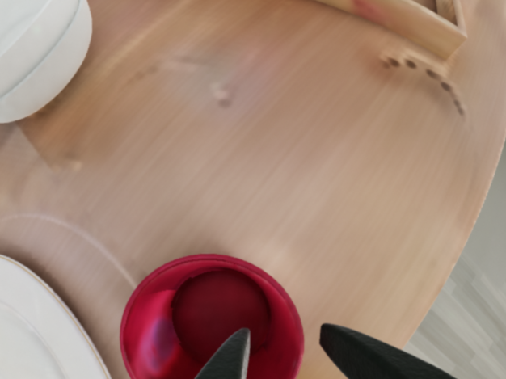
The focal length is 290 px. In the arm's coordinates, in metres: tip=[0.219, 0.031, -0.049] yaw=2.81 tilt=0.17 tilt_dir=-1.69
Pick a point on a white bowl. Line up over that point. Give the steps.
White bowl: at (27, 2)
Where the gripper would land: (276, 318)
Offset right in the picture ≈ -0.245 m
Offset up in the picture ≈ 0.293 m
Picture right, in the arm's axes = (cos(yaw), sin(yaw)) = (cos(2.81), sin(2.81)) = (-0.946, 0.326)
Picture up, in the arm's axes = (-sin(yaw), cos(yaw)) = (-0.326, -0.946)
Move = offset right × picture right + offset up × picture up = -0.245 × (-0.946, 0.326) + 0.293 × (-0.326, -0.946) = (0.136, -0.357) m
Goal = tip + move = (0.219, 0.031) + (0.136, -0.357) = (0.355, -0.326) m
Distance to move = √(0.136² + (-0.357)²) = 0.382 m
Lined up to begin with (within 0.02 m)? 0.382 ≥ 0.02, so no
